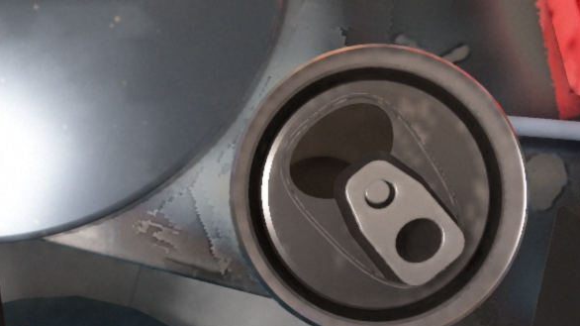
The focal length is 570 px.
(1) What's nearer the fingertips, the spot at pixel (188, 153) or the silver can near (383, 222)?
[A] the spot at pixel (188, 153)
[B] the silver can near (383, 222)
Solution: B
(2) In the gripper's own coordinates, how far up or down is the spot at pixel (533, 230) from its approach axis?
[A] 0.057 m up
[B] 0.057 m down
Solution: B
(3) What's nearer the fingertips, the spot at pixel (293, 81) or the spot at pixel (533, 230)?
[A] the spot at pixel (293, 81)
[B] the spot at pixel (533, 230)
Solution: A
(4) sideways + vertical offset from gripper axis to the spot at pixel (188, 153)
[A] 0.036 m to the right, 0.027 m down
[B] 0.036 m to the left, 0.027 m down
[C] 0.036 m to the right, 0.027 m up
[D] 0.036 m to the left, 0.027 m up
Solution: B
